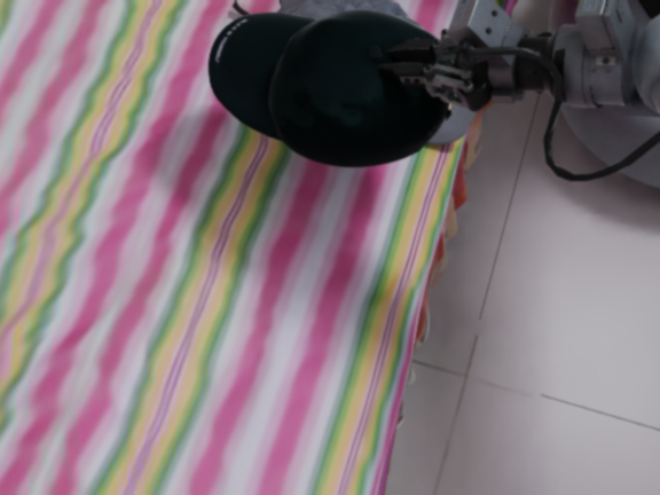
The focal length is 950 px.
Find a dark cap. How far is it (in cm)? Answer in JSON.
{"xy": [335, 124], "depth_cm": 95.0}
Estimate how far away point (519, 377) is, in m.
1.60
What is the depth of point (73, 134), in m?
1.21
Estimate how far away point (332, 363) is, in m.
1.08
